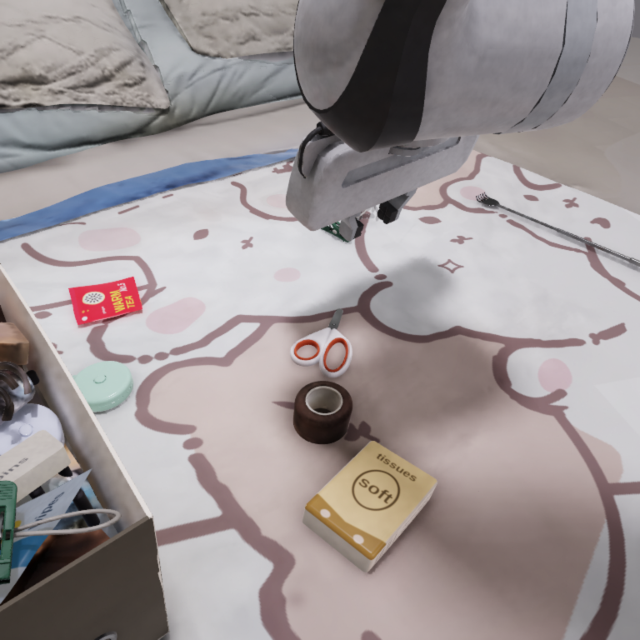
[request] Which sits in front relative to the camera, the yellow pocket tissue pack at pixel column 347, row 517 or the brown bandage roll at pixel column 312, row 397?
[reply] Between the yellow pocket tissue pack at pixel column 347, row 517 and the brown bandage roll at pixel column 312, row 397, the lens is nearest to the yellow pocket tissue pack.
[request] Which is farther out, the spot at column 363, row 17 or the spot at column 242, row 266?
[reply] Of the spot at column 363, row 17 and the spot at column 242, row 266, the camera is farther from the spot at column 242, row 266.
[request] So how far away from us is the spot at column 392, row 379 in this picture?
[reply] The distance between the lens and the spot at column 392, row 379 is 435mm.
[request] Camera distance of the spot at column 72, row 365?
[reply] The spot at column 72, row 365 appears at a camera distance of 451mm.
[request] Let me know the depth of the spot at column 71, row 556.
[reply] Looking through the camera, the spot at column 71, row 556 is about 247mm away.
